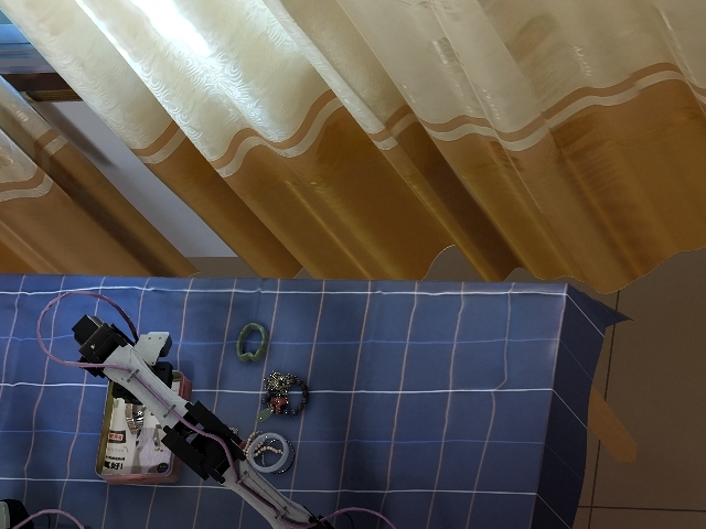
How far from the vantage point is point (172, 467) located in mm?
4362

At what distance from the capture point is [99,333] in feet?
13.046

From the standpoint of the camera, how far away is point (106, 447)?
4449 millimetres

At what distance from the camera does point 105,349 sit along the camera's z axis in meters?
3.967

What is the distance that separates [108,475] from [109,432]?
4.21 inches

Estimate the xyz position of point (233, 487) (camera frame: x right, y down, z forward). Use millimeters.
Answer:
(-198, 370, 3949)

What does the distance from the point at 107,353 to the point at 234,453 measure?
0.273 meters

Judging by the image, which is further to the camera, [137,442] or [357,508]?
[137,442]

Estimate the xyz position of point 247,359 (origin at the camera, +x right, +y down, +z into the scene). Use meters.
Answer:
(-0.196, 0.177, 4.435)

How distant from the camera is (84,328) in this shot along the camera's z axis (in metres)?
4.060

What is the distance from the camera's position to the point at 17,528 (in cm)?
426.3

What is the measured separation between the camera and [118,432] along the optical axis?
447.0 cm

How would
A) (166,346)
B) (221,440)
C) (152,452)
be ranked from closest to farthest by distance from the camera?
(221,440) → (166,346) → (152,452)

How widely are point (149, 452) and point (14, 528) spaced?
0.308 metres

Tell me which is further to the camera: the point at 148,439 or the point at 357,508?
the point at 148,439

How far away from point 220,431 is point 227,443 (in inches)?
1.19

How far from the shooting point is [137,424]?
445.5cm

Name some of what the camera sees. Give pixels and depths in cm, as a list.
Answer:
- green jade bracelet (256,358): 441.7 cm
- white jade bangle (285,453): 430.7 cm
- silver metal band watch (132,427): 444.7 cm
- metal tin box (173,475): 437.0 cm
- metallic bead chain (288,384): 437.1 cm
